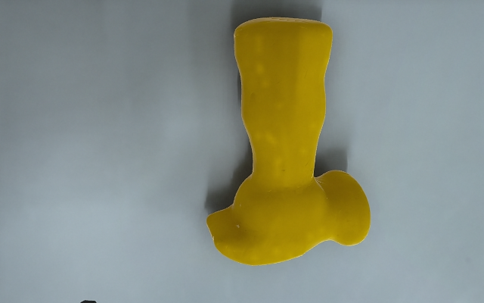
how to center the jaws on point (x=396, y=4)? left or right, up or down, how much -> Right by 7.4 cm, then up by 6.0 cm
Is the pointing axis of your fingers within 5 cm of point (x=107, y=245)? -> Nope
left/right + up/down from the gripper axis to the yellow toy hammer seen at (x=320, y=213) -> Right by 3.8 cm, then down by 2.5 cm
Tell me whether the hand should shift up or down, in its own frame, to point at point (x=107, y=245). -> Down
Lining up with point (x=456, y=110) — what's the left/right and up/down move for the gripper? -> Right by 12.1 cm, then up by 0.2 cm
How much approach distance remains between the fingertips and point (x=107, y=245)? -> 9.9 cm
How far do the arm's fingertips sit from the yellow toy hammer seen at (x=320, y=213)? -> 10.2 cm
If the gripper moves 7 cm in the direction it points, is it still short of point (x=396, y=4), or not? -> Yep
